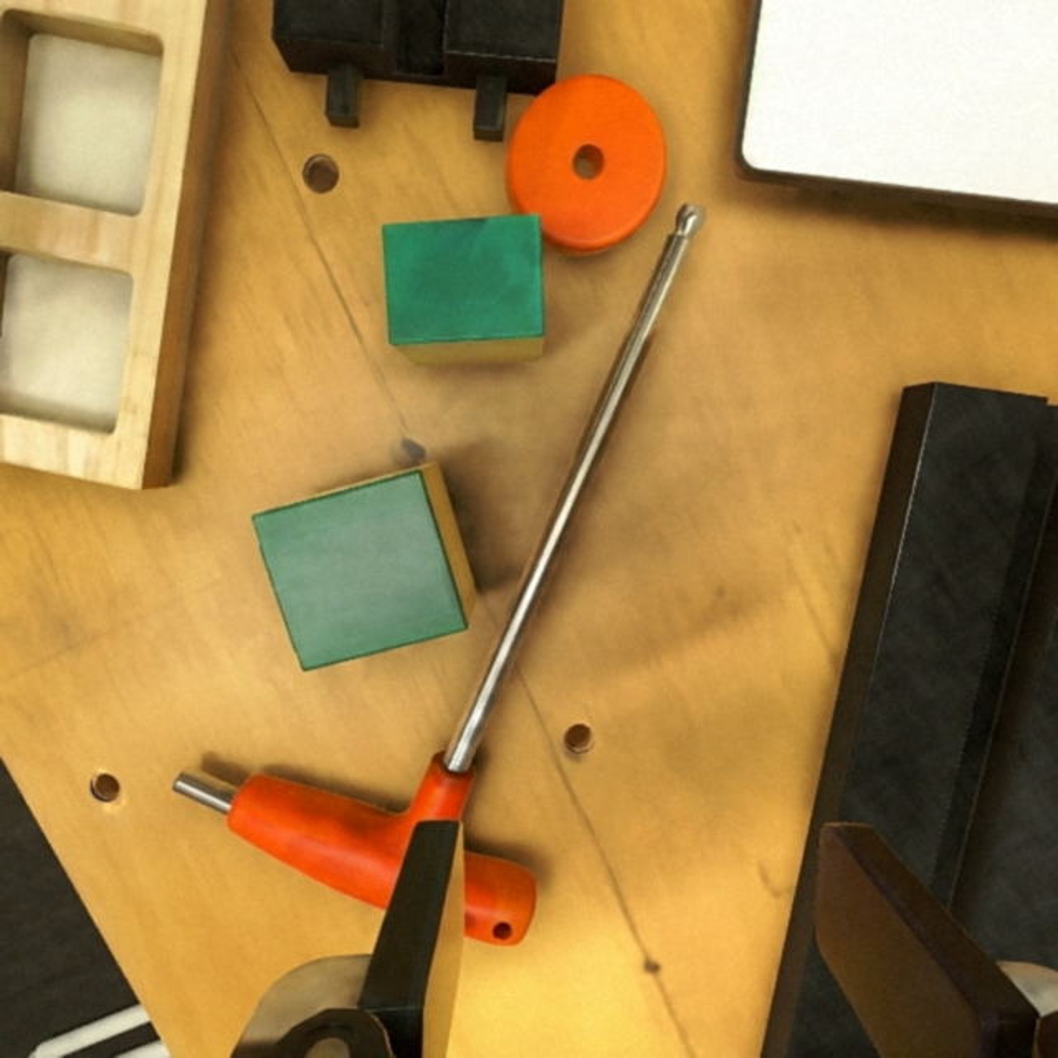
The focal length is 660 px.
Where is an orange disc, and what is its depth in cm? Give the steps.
Location: (569, 205)
Edge pixels: (531, 102), (641, 225)
Size in the image = sqrt((641 - 531)^2 + (225 - 102)^2) = 165 px
Actual size ≈ 3.7 cm
Depth = focal length * actual size / size in the image = 660 * 3.7 / 165 = 14.8 cm
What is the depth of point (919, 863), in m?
0.162
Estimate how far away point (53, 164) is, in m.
0.158
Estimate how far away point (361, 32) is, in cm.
14.3
